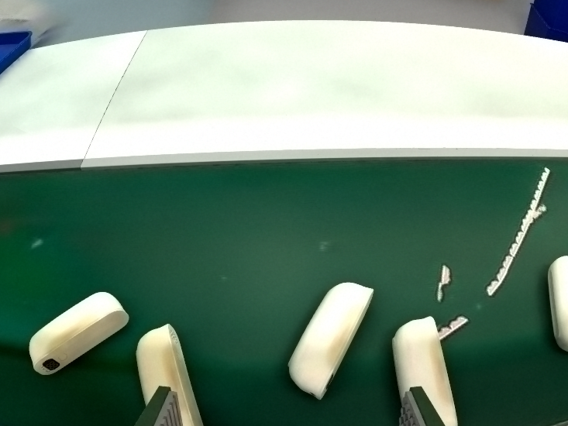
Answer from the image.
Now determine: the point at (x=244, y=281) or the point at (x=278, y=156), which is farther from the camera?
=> the point at (x=278, y=156)
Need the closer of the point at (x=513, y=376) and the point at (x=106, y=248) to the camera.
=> the point at (x=513, y=376)
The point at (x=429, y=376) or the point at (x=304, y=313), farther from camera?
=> the point at (x=304, y=313)
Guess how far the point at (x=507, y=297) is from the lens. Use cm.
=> around 37.1 centimeters
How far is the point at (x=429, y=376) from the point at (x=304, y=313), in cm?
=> around 13.3 centimeters
